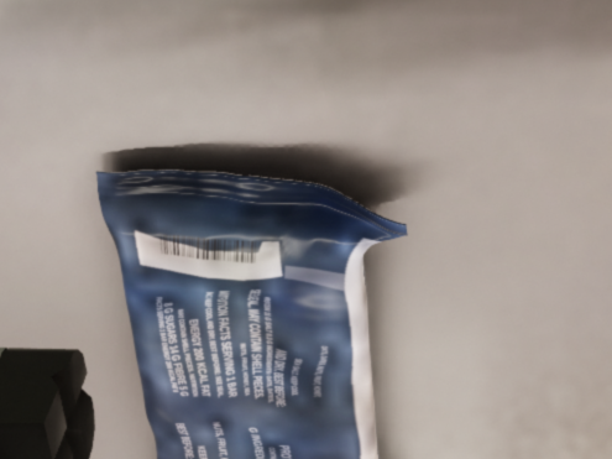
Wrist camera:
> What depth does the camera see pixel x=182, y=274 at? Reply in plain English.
23.3 centimeters from the camera.
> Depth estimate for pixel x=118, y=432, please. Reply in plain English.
28.1 centimeters, roughly.
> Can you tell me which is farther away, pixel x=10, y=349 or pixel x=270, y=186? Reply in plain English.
Pixel x=270, y=186 lies farther out.
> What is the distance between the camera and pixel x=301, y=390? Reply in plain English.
Estimated at 24.9 centimeters.
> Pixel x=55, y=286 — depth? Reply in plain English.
I'd say 25.6 centimeters.
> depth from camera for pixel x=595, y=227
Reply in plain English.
Maybe 23.4 centimeters.
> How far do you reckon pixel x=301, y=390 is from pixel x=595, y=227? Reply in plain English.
I get 7.8 centimeters.
